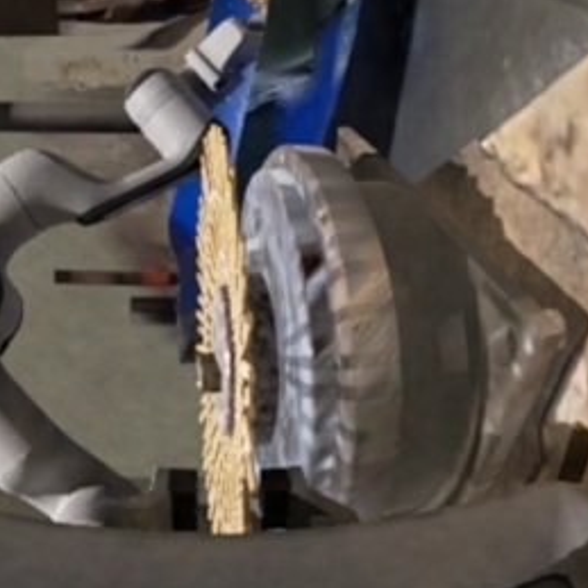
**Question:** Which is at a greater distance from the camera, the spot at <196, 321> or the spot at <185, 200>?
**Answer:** The spot at <185, 200>

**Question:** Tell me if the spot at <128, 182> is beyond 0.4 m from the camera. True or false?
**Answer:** True

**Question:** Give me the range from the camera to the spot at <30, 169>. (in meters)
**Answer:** 0.563 m

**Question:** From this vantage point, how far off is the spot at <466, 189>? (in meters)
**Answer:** 0.247 m

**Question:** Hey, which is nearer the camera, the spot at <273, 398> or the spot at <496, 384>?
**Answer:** The spot at <496, 384>

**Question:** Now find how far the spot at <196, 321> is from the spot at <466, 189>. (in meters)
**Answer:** 0.726 m

